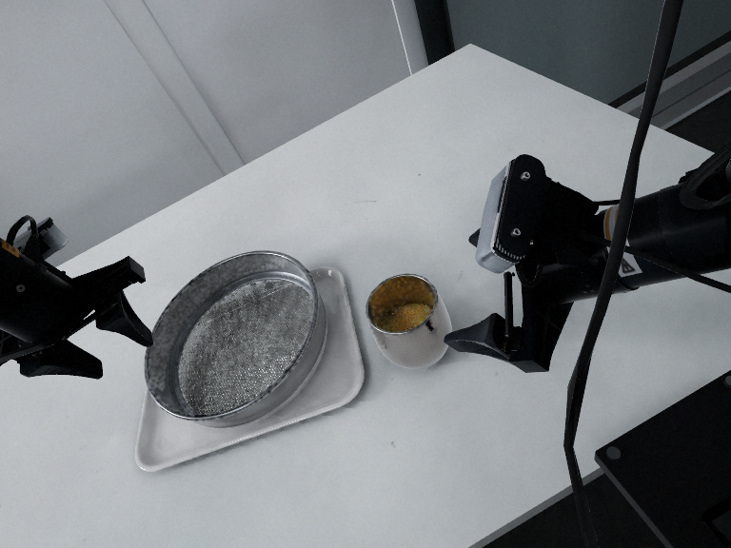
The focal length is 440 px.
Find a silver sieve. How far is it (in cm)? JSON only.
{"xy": [181, 325], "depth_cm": 54.9}
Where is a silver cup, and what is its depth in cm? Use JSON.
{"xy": [427, 338], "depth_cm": 38.9}
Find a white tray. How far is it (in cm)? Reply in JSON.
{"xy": [326, 384], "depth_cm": 45.8}
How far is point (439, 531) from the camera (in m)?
0.345
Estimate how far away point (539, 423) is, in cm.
37.2
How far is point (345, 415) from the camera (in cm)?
43.3
